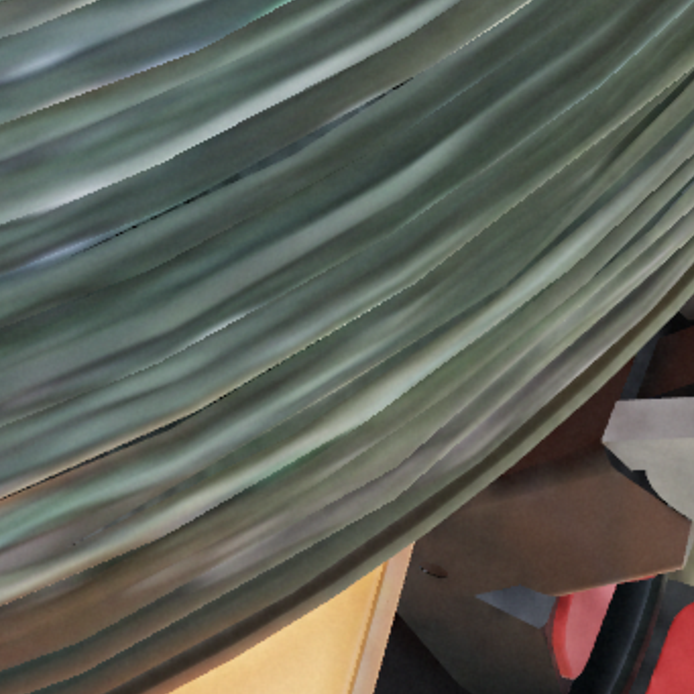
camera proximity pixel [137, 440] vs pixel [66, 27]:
pixel [66, 27]
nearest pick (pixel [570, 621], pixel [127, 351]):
pixel [127, 351]
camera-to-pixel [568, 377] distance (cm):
49.5
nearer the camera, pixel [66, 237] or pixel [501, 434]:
pixel [66, 237]
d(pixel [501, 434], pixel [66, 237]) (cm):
9.8
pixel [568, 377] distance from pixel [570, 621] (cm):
40.7
